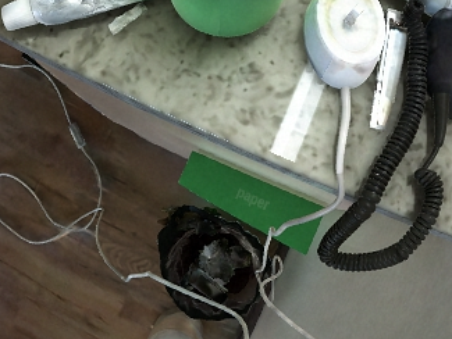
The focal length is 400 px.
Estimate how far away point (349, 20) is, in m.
0.21
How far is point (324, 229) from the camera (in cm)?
73.7
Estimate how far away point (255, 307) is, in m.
0.97
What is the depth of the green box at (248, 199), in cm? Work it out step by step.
Physical size ~ 7.3 cm
Edges: (240, 220), (258, 179)
Apparent size = sqrt((258 - 240)**2 + (220 - 179)**2) = 45 px
Depth = focal length * physical size / apparent size = 400 * 7.3 / 45 = 64.9 cm
